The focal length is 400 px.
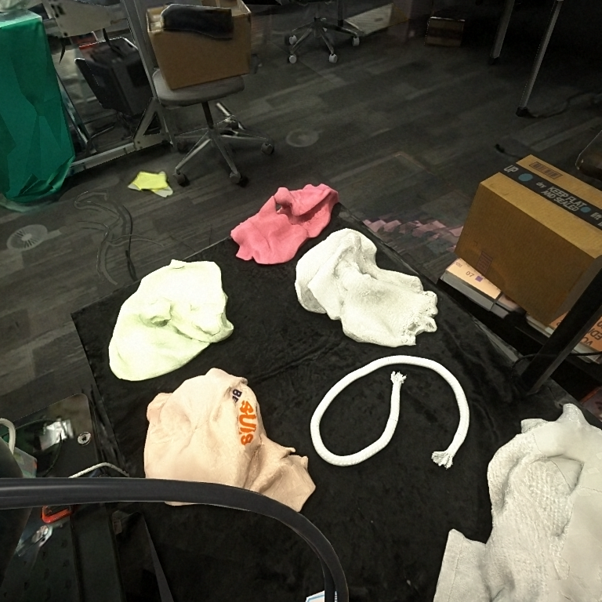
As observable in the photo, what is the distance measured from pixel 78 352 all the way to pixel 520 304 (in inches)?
68.67

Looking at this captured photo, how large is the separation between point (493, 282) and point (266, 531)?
0.929 meters

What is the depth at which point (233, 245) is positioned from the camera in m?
0.862

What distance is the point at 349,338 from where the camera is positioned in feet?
2.291

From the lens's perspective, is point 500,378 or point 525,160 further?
point 525,160

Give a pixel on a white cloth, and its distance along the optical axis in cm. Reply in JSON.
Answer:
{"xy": [347, 270], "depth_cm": 66.4}

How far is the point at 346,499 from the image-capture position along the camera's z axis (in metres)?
0.542

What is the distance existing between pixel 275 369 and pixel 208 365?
0.382 ft

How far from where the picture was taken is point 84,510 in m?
0.592

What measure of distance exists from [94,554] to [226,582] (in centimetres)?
20.4

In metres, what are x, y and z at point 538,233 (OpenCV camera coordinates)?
(0.563, -0.161, 0.953)

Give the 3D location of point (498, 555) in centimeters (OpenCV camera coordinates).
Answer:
(22.4, 28.7, 45.5)

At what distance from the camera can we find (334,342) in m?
0.695

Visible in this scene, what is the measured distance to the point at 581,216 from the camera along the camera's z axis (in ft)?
3.088

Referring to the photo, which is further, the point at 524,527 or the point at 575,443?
the point at 575,443

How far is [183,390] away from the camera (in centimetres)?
57.3

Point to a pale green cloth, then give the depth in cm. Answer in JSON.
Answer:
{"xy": [179, 318], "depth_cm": 70.6}

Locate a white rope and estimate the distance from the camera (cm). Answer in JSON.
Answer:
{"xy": [315, 431], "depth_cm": 58.9}

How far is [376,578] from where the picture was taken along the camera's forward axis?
1.596ft

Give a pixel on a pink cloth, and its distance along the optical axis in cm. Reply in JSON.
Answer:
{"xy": [277, 244], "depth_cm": 82.1}

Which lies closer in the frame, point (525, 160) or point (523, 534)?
point (523, 534)
